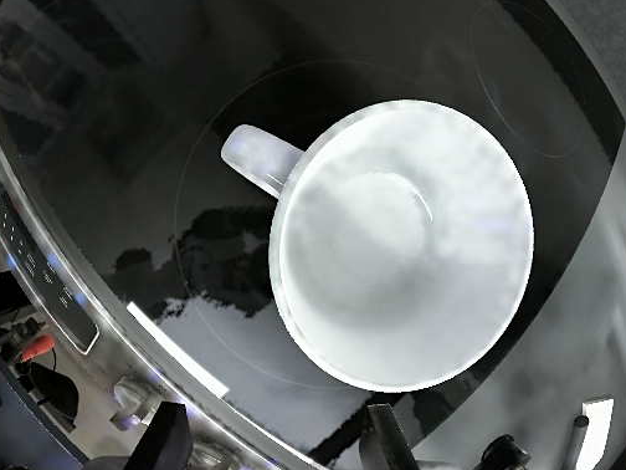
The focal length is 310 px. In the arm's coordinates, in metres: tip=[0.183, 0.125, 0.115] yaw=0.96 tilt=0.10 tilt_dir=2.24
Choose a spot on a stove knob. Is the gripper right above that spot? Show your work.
Stove knob: at (132, 407)
Where the gripper would land: (275, 318)
Error right in the picture ≈ -0.111 m
Error up in the picture ≈ -0.082 m
Picture right, in the arm's axes = (cos(yaw), sin(yaw)) = (cos(0.96), sin(0.96)) = (0.574, 0.819)
Picture up, in the arm's axes = (-sin(yaw), cos(yaw)) = (-0.819, 0.574)
Move = error right · picture right + error up · picture up = -0.111 · (0.574, 0.819) + (-0.082) · (-0.819, 0.574) = (0.003, -0.138) m
New position = tip + move = (0.183, 0.125) + (0.003, -0.138) = (0.186, -0.013) m
Length of the move = √(0.003² + (-0.138)²) = 0.138 m
Lined up (within 0.02 m)? 0.138 ≥ 0.02, so no
